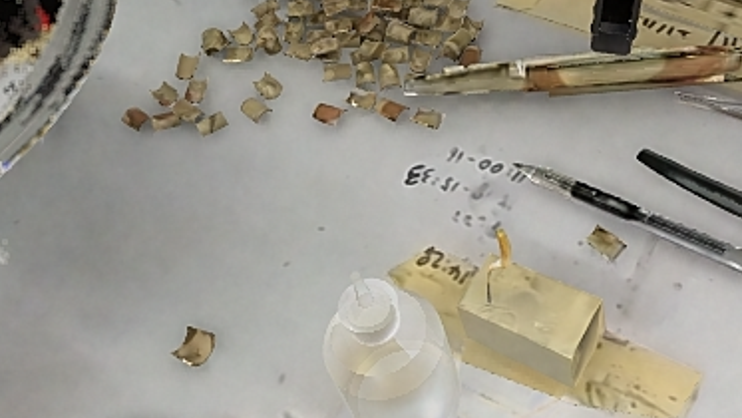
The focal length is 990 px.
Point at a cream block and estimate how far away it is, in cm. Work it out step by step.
Location: (528, 305)
Edges: (468, 286), (596, 348)
Size in the image = sqrt((596 - 468)**2 + (348 - 286)**2) = 142 px
Physical size ~ 5.9 cm
Distance from the camera = focal length * physical size / size in the image = 990 * 5.9 / 142 = 41.1 cm
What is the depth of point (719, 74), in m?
0.496
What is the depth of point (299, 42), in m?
0.556
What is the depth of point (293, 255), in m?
0.472
